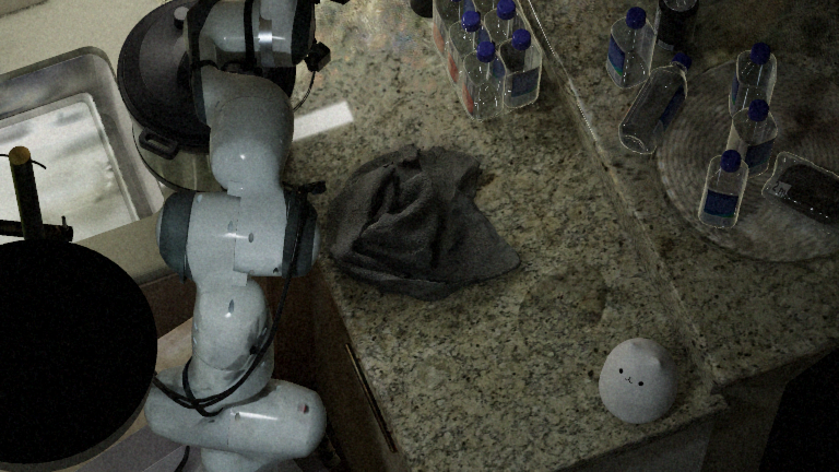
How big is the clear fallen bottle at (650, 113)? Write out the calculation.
Real size ~ 16.6 cm
Opposite edges: (629, 149), (681, 63)
Size in pixels = sqrt((681 - 629)**2 + (149 - 63)**2) = 100 px
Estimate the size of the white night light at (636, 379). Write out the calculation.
Real size ~ 12.4 cm
Opposite edges: (604, 363), (674, 399)
Size in pixels = sqrt((674 - 604)**2 + (399 - 363)**2) = 79 px
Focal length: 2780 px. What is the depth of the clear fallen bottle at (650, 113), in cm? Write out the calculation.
Depth = focal length * real size / size in pixels = 2780 * 16.6 / 100 = 461.5 cm
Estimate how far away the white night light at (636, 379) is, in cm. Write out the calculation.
Depth = focal length * real size / size in pixels = 2780 * 12.4 / 79 = 436.4 cm
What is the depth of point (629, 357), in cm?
423.3
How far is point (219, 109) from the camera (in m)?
3.713
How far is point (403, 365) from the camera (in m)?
4.376
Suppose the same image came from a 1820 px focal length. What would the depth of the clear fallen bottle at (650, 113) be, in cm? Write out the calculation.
Depth = focal length * real size / size in pixels = 1820 * 16.6 / 100 = 302.1 cm
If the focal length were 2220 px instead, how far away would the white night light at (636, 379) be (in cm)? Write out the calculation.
Depth = focal length * real size / size in pixels = 2220 * 12.4 / 79 = 348.5 cm
